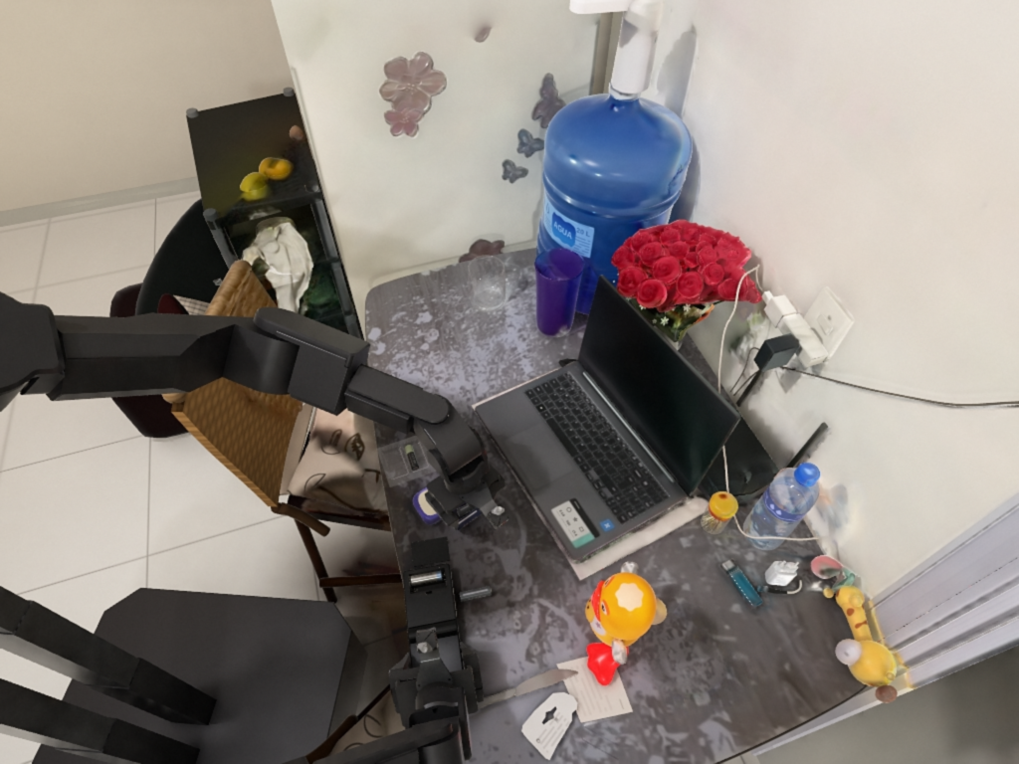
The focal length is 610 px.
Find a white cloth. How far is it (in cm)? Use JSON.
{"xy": [289, 254], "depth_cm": 172.5}
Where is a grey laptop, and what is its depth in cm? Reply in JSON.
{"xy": [604, 492], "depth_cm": 105.9}
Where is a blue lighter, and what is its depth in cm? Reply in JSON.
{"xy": [754, 599], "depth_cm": 94.7}
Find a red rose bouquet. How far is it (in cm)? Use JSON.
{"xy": [687, 255], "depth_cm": 97.3}
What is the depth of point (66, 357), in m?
0.657
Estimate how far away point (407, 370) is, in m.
1.249
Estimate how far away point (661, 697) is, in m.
0.871
